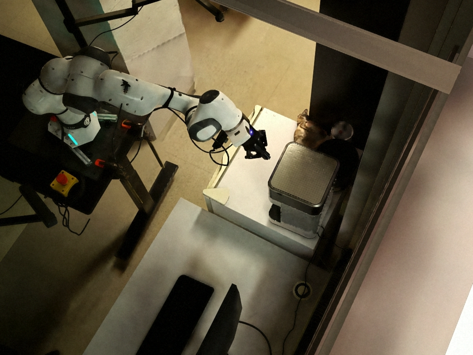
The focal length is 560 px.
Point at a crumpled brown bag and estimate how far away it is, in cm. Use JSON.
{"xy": [311, 137], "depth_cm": 231.8}
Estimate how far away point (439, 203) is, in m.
0.868
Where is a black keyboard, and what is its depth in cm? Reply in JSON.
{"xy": [162, 341], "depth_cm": 219.2}
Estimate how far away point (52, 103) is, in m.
2.017
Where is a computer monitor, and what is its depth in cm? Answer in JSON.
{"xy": [211, 344], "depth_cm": 172.6}
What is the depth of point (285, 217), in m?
2.099
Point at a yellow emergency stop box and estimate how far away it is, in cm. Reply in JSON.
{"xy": [64, 183], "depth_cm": 221.9}
